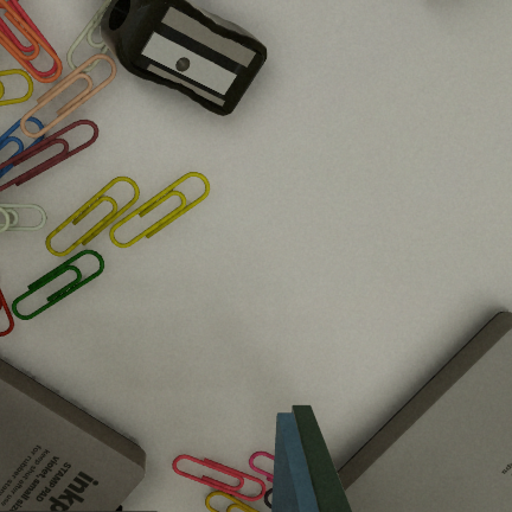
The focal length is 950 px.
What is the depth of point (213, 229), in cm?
24.2
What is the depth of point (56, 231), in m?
0.241
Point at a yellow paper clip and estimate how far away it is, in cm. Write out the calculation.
Location: (170, 219)
Opposite edges: (114, 243), (207, 177)
Apparent span = √((207 − 114)² + (243 − 177)²) = 114 px
True span ≈ 2.9 cm
Distance = focal length × true span ÷ apparent span = 950 × 2.9 ÷ 114 = 24.2 cm
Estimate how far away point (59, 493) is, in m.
0.258
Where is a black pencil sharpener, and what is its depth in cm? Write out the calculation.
Location: (193, 44)
Opposite edges: (106, 9), (251, 81)
Apparent span = √((251 − 106)² + (81 − 9)²) = 162 px
True span ≈ 3.7 cm
Distance = focal length × true span ÷ apparent span = 950 × 3.7 ÷ 162 = 21.7 cm
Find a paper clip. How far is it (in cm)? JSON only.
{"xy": [25, 177], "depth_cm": 23.5}
